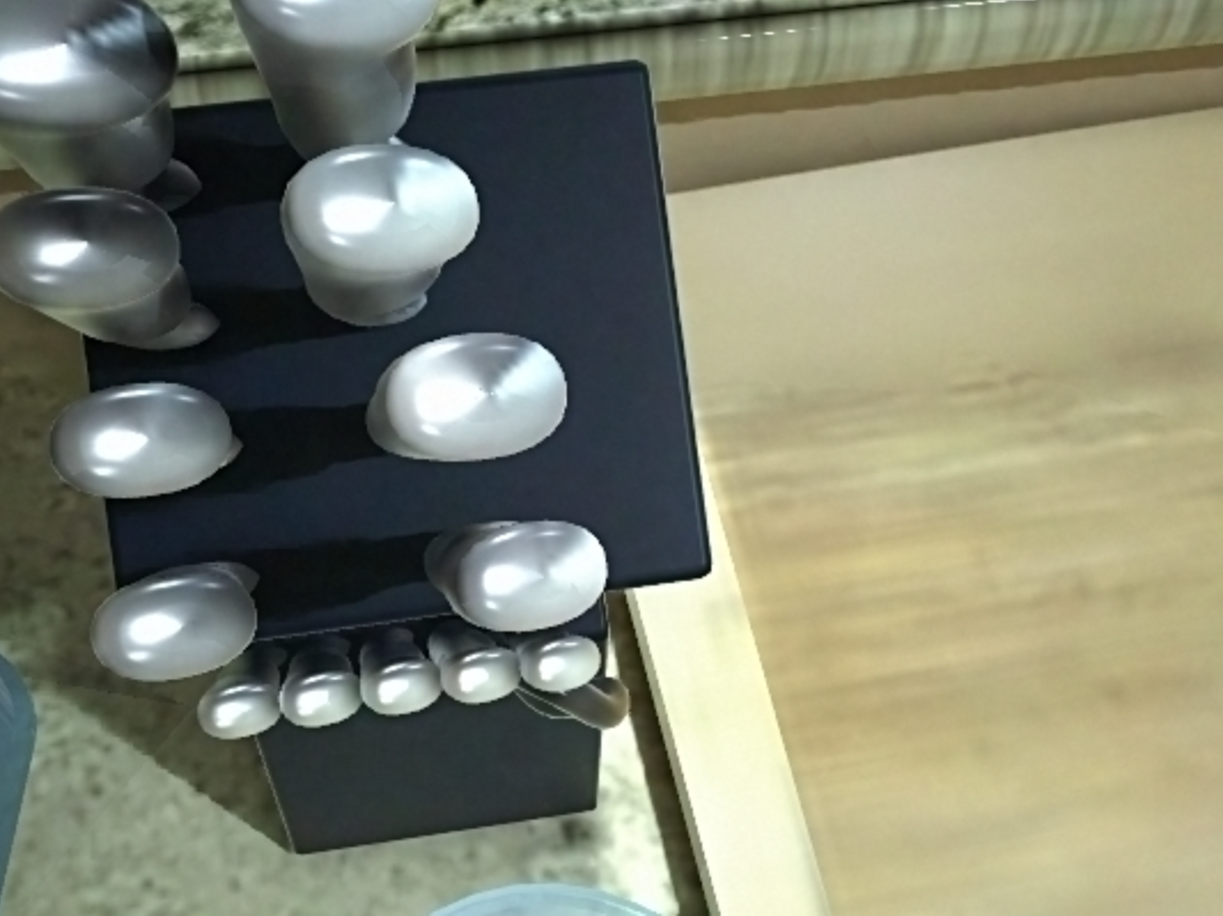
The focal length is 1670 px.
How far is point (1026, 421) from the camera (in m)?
0.554
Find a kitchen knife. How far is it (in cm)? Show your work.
Position in the image: (549, 579)
Edge pixels: (515, 521), (515, 630)
Apparent size = 630 − 521 = 109 px
Physical size ≈ 1.6 cm
Distance from the camera = focal length × physical size ÷ apparent size = 1670 × 1.6 ÷ 109 = 24.5 cm
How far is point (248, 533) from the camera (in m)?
0.354
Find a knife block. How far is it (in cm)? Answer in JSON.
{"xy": [255, 262], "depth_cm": 35.5}
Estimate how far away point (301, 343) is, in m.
0.356
